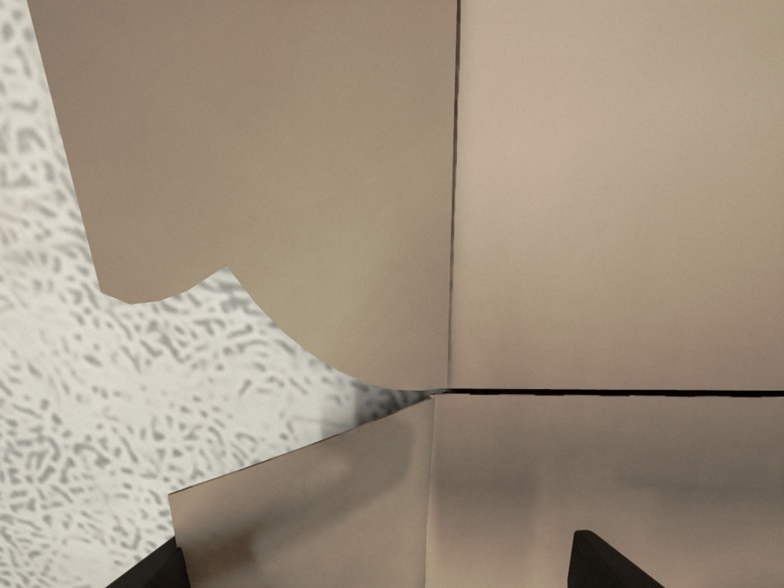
Distance from the fingertips to the spot at pixel (x=517, y=516): 40 mm.
Relative to my fingers, the spot at pixel (x=537, y=99) is on my right.
Expressed in the hand's own frame, the displacement to the spot at pixel (x=505, y=347) is 24 mm to the right, 34 mm up and 20 mm forward.
In the gripper's own frame, the spot at pixel (x=537, y=99)'s up/down displacement from the approach line is 81 mm up.
